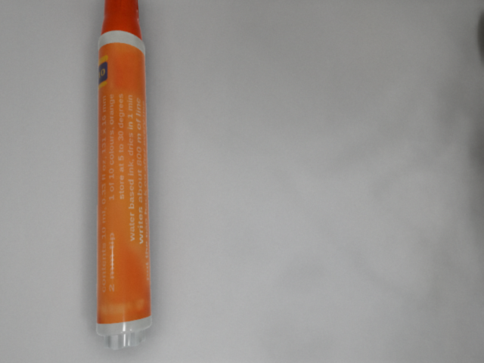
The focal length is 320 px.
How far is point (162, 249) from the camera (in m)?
0.11
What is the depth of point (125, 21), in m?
0.12
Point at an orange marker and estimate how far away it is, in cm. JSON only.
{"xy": [122, 51], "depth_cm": 11.2}
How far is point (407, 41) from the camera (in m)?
0.17
